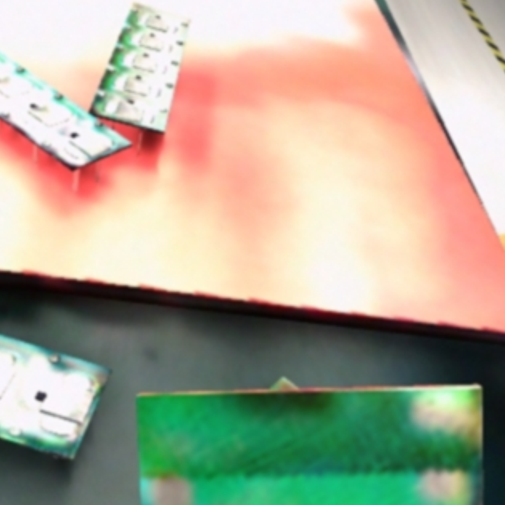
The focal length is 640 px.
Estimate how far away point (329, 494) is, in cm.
7.7
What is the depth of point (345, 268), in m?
0.354
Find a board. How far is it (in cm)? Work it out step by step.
Location: (146, 92)
Edges: (107, 64), (174, 91)
Size in pixels = √((174 - 107)² + (91 - 64)²) = 72 px
Physical size ≈ 4.2 cm
Depth = focal length × physical size / size in pixels = 640 × 4.2 / 72 = 37.3 cm
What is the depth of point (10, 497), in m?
0.230
